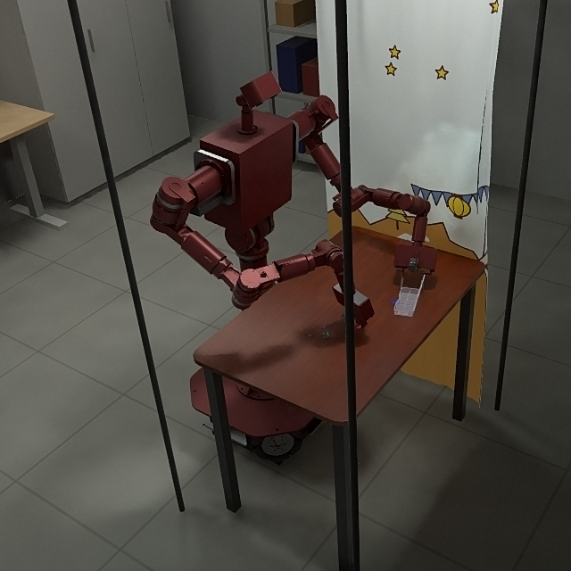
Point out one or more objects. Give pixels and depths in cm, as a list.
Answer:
- clear plastic sorting box (408, 307): 258.5 cm

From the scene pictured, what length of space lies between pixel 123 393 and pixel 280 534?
1.086 metres

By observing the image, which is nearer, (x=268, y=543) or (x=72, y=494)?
(x=268, y=543)

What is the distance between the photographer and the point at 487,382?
11.074 ft

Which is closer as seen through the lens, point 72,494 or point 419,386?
point 72,494

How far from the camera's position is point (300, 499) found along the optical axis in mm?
2910

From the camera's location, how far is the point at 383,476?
2.972 meters

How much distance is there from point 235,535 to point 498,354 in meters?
1.493

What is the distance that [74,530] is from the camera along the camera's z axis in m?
2.862

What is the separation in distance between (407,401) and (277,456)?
25.28 inches

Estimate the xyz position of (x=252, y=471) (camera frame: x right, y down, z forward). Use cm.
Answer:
(-13.2, 73.6, 304.1)

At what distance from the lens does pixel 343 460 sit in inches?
90.78

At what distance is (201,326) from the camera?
3865 millimetres

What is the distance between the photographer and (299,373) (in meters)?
2.365

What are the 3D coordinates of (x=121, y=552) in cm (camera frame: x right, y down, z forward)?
(-58.8, 96.1, 276.4)

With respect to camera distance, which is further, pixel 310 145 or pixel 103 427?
pixel 103 427

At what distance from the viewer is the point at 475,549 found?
105.30 inches

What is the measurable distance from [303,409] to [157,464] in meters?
1.100
